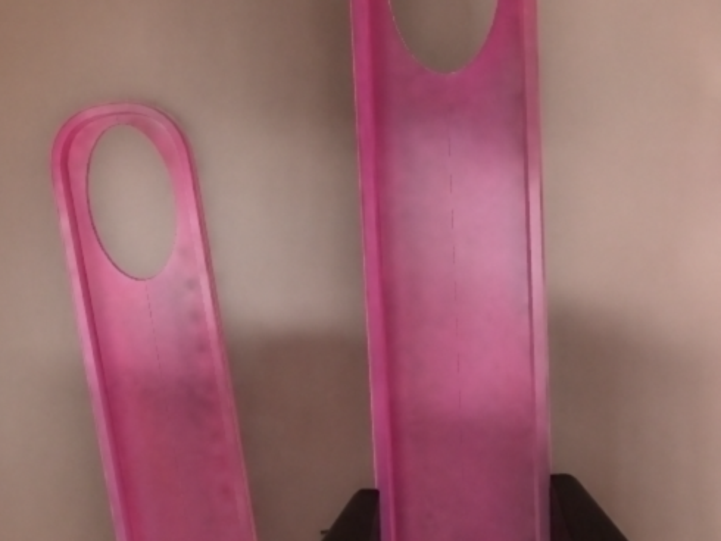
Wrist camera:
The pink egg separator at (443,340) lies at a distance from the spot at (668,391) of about 7 cm.
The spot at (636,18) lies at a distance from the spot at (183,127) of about 8 cm.
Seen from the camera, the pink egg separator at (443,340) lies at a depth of 11 cm.
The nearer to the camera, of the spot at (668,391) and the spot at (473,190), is the spot at (473,190).
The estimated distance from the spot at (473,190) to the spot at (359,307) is 5 cm.
